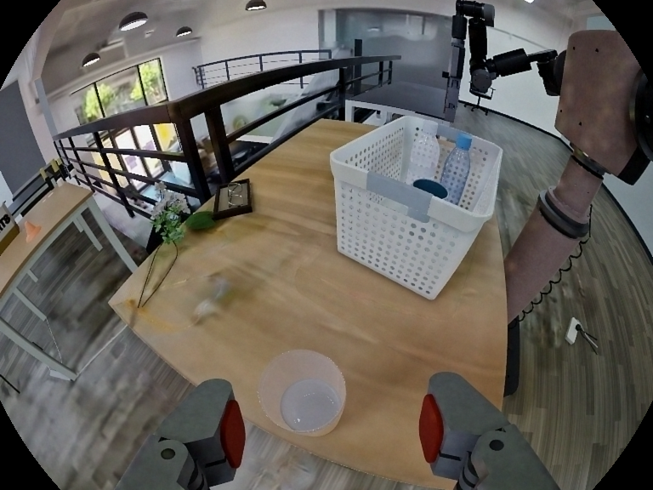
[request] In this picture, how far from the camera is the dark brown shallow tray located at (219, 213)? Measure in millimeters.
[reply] about 580 mm
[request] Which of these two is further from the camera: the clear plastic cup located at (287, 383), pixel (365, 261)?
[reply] pixel (365, 261)
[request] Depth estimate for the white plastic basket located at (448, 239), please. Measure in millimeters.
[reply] about 314 mm
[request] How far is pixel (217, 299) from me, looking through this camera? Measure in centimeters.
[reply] about 42.9 cm
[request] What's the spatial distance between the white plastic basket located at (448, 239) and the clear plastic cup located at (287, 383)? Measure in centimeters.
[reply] about 27.3 cm
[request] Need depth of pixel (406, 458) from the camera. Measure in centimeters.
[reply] about 23.8 cm
